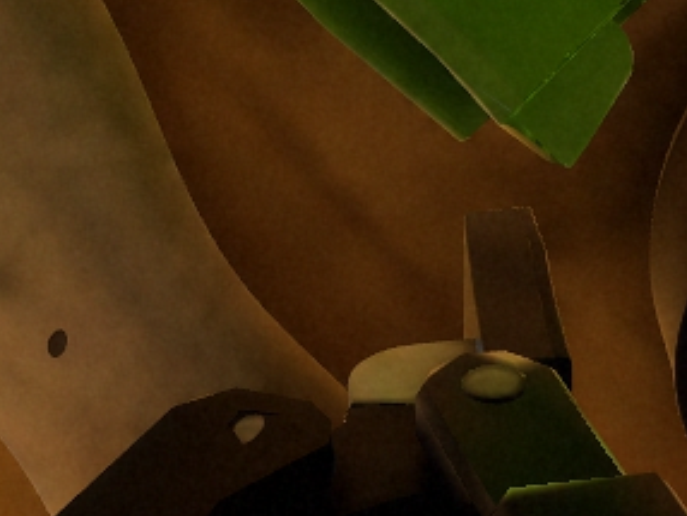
Tell me the distance from the camera to pixel (323, 430). 11.8 cm
Pick the farther one: pixel (467, 176) or pixel (520, 452). Pixel (467, 176)
Distance from pixel (347, 234) to pixel (676, 198)? 3.9 cm
